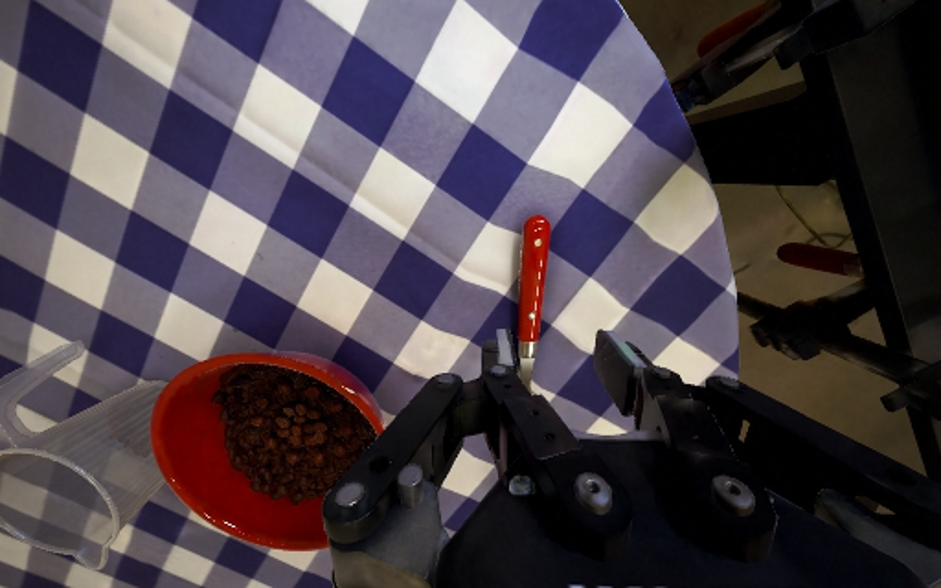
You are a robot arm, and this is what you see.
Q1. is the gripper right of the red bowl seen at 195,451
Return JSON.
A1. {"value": true}

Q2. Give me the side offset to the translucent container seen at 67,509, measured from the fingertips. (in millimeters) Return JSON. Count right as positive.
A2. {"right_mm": -313}

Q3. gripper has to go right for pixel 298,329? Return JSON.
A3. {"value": false}

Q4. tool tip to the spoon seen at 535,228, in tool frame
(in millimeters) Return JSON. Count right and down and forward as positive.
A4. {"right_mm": 0, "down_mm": -48, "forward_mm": 67}

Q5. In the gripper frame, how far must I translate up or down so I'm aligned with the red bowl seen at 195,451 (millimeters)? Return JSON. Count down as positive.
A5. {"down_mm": 110}

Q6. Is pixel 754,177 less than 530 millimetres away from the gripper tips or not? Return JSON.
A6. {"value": true}

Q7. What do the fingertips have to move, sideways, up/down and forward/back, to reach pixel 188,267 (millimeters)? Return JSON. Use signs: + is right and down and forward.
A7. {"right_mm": -241, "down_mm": -18, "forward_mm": 80}

